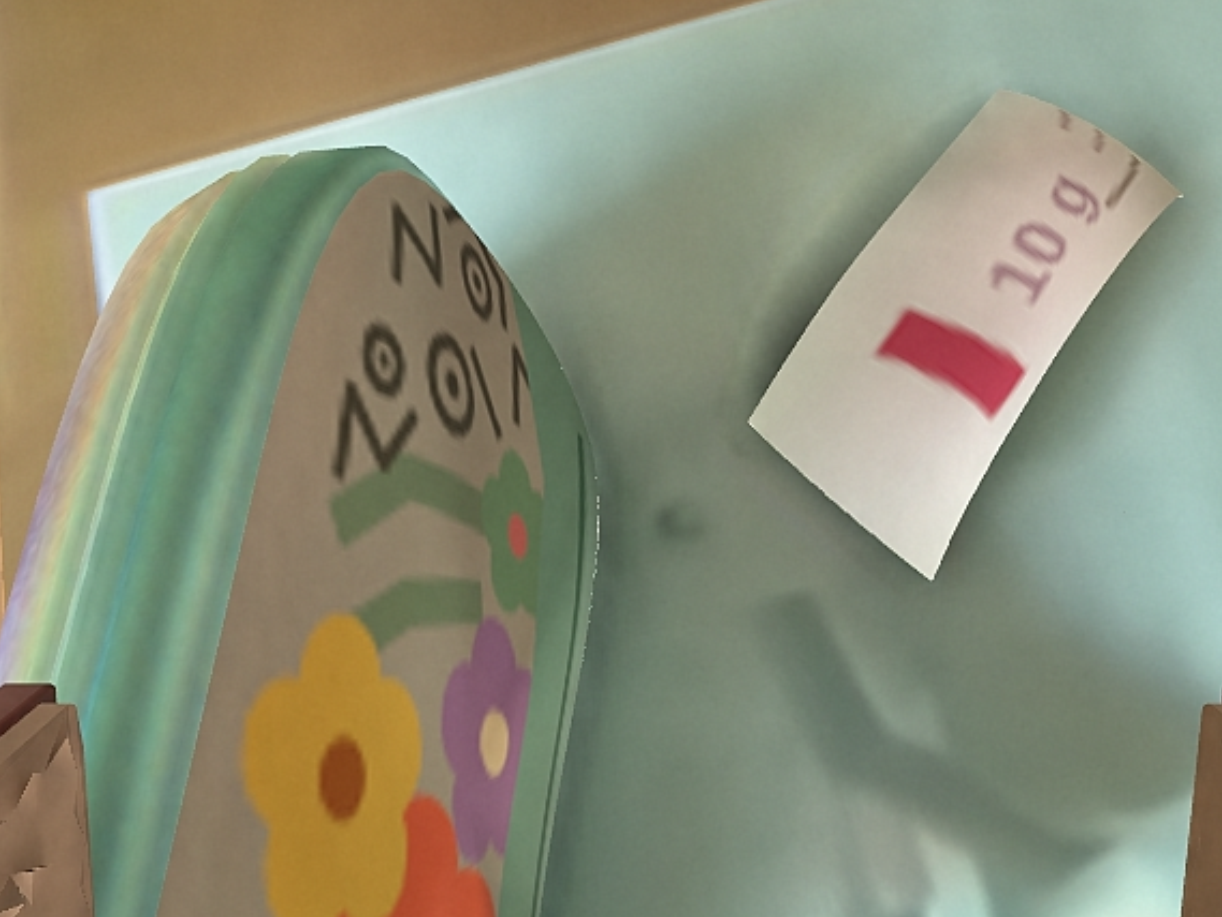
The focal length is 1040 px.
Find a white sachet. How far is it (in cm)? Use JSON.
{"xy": [930, 389], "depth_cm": 22.5}
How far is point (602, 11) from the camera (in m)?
0.293
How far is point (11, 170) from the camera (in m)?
0.288
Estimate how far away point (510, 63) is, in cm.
28.9
